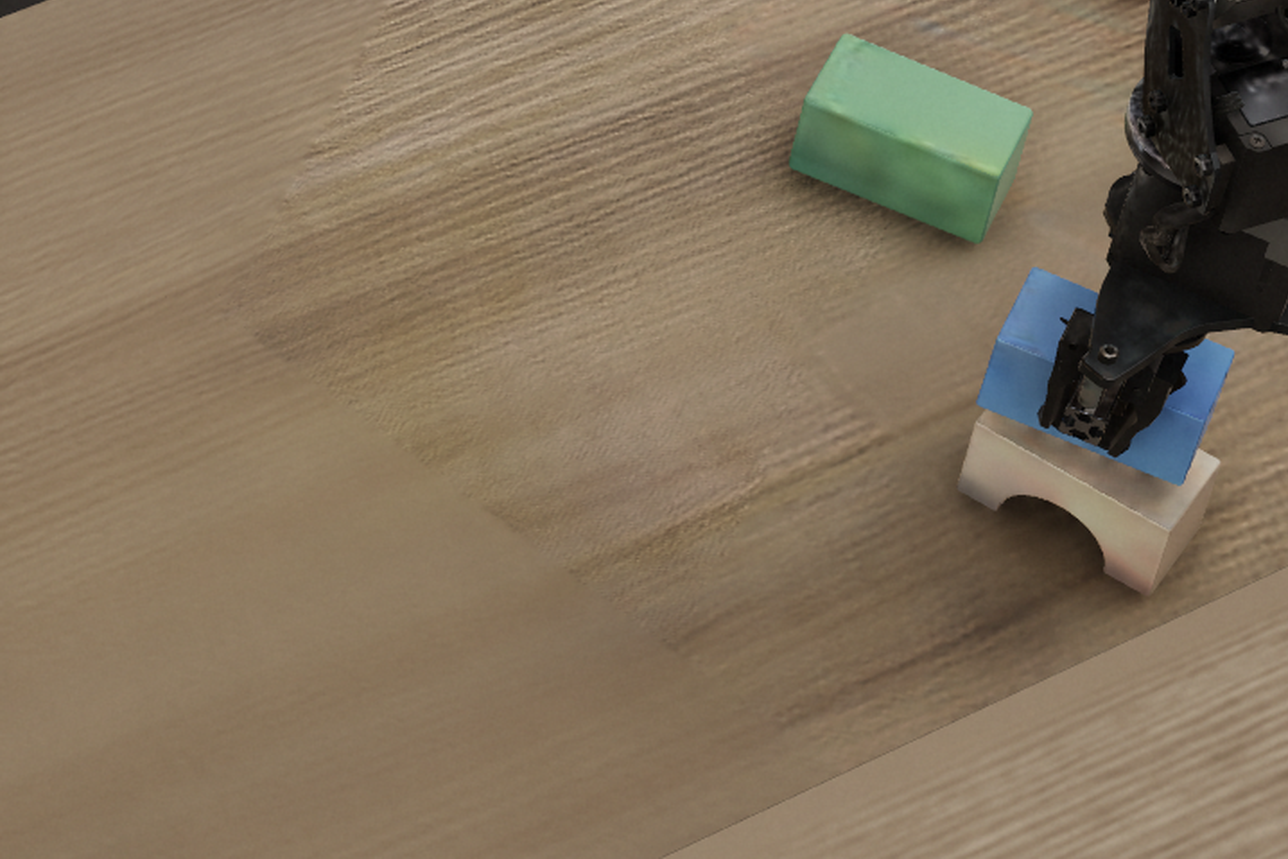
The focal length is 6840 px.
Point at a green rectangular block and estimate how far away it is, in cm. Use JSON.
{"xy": [865, 115], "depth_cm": 186.3}
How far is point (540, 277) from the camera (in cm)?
184.6
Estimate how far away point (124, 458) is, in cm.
178.2
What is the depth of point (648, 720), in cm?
175.8
